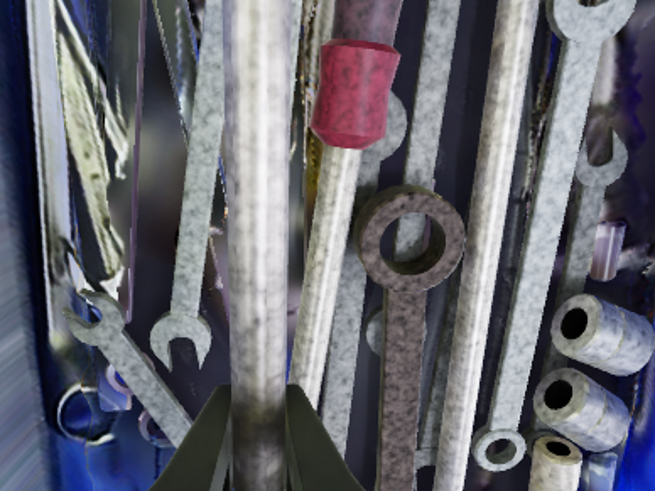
how far away is the open ended spanner near 98,334 from the camera in this shot
Answer in millimetres. Tell me briefly.
From the lens, the open ended spanner near 98,334 is about 189mm away.
what depth is the long grey metal rod near 250,4 at
Answer in millimetres. Tell me briefly.
The distance between the lens and the long grey metal rod near 250,4 is 69mm.
At what distance from the camera does the wide socket near 608,415 appear? Answer in millimetres. Tell me briefly.
The depth of the wide socket near 608,415 is 206mm.
Estimate how far from the lens the brown ring spanner near 405,353 is. Answer in millimetres. Tell me briefly.
The distance from the camera to the brown ring spanner near 405,353 is 202mm.
In the actual world, the brown ring spanner near 405,353 is how far from the wide socket near 608,415? Answer in millimetres. Tell me briefly.
Going straight from the brown ring spanner near 405,353 to the wide socket near 608,415 covers 79mm.
